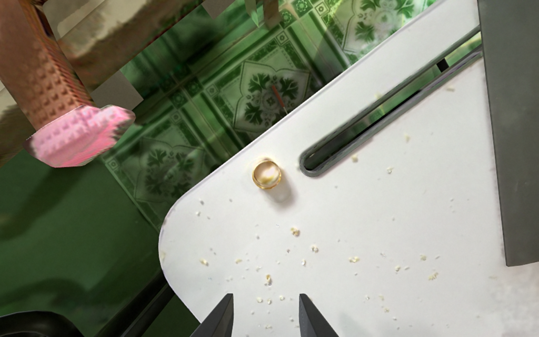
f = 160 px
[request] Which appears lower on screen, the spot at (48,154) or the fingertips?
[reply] the fingertips
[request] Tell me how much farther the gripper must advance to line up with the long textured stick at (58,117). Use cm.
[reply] 3.6
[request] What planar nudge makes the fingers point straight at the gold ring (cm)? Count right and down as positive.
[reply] (0.3, -4.5)
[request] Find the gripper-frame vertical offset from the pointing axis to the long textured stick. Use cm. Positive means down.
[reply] -9.3
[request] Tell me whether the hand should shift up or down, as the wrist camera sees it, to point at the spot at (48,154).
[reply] up
